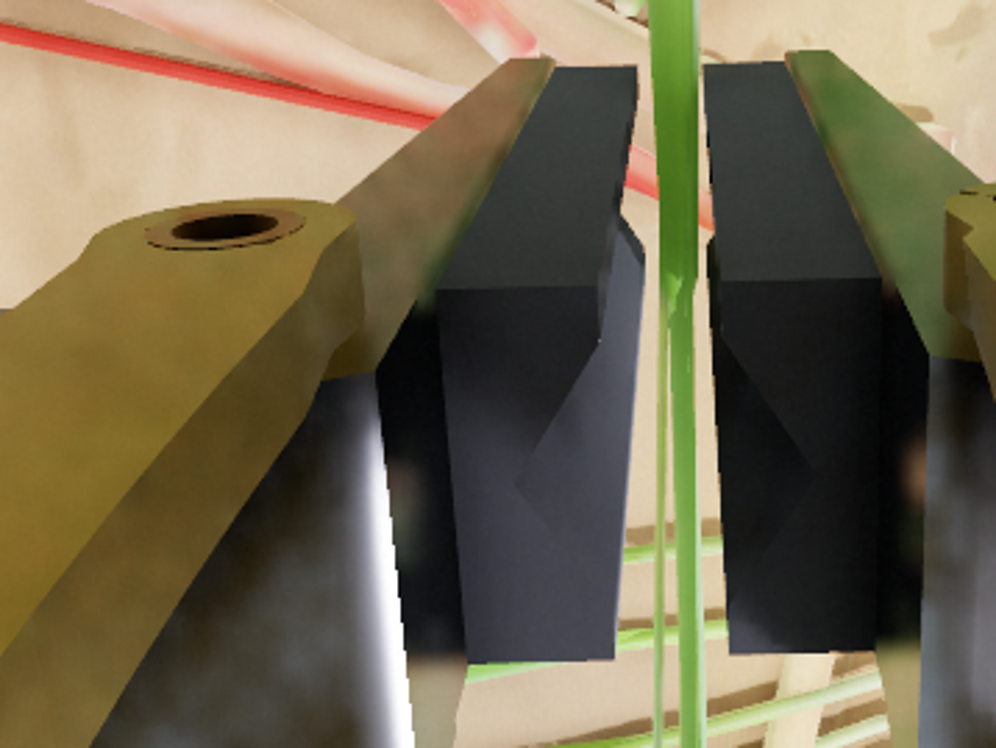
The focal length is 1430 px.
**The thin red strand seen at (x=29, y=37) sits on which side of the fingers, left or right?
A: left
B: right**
A

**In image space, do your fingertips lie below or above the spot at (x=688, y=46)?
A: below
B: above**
A

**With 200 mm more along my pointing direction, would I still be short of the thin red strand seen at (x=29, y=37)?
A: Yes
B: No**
B

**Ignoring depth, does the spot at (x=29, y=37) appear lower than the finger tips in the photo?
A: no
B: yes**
A

